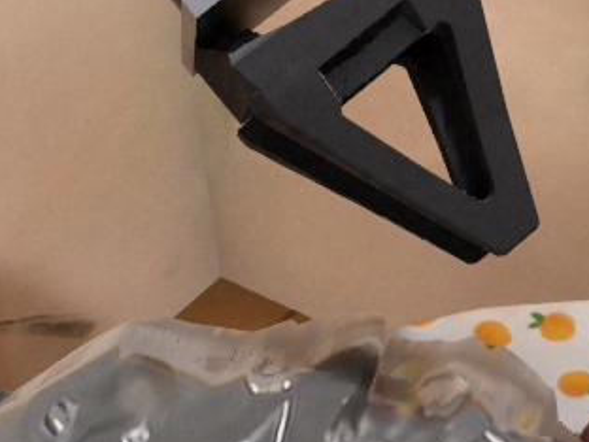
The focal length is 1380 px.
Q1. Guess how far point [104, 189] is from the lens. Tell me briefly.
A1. Looks like 1.70 m.

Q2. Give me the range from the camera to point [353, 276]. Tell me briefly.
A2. Roughly 1.78 m.

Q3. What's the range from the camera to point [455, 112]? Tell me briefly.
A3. Roughly 0.40 m.

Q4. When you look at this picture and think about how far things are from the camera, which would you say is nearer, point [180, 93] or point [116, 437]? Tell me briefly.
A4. Should be point [116, 437].

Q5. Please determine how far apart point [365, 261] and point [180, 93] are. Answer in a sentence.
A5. That's roughly 0.32 m.

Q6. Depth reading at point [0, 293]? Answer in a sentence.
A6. It's roughly 1.61 m from the lens.

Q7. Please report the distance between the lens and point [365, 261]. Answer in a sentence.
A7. Its depth is about 1.75 m.

